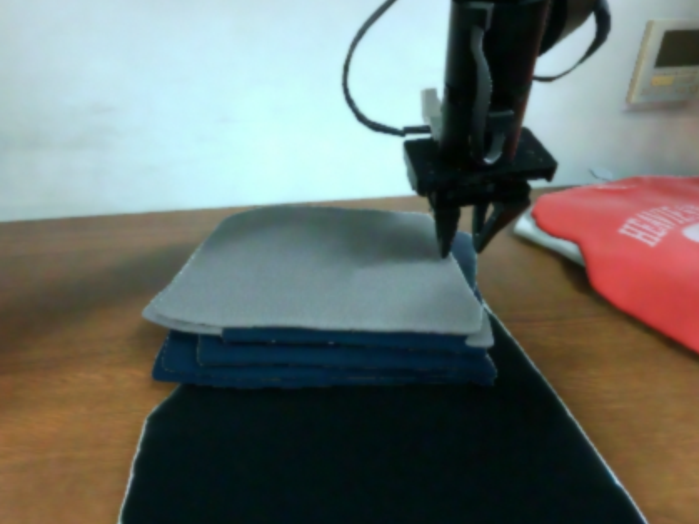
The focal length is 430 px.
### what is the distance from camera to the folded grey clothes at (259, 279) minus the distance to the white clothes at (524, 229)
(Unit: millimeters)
-222

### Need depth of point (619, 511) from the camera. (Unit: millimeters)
242

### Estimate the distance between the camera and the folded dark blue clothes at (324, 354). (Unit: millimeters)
319

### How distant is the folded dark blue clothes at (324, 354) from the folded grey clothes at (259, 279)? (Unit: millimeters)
98

